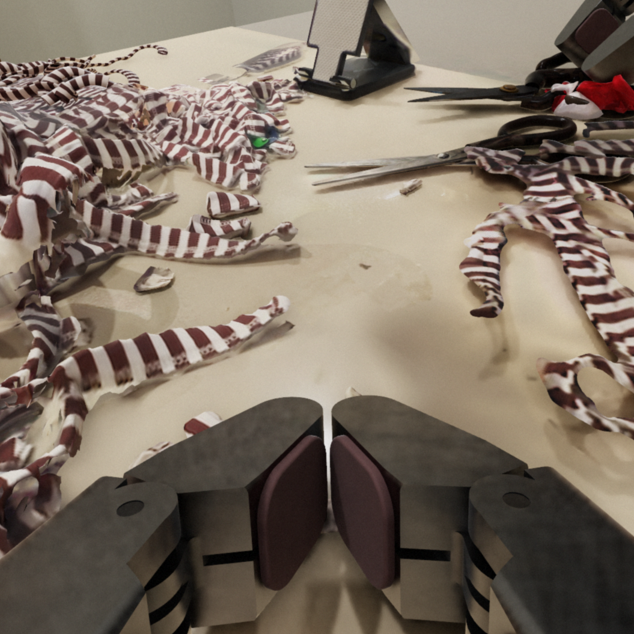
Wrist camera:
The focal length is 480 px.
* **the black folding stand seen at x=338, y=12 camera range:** 42.5 cm.
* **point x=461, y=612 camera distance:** 10.6 cm.
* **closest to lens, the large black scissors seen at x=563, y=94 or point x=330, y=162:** Point x=330, y=162.
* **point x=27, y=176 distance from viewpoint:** 19.2 cm.
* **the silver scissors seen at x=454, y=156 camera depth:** 32.4 cm.
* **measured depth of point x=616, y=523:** 8.4 cm.
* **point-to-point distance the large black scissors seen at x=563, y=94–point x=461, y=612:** 41.7 cm.
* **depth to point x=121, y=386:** 19.2 cm.
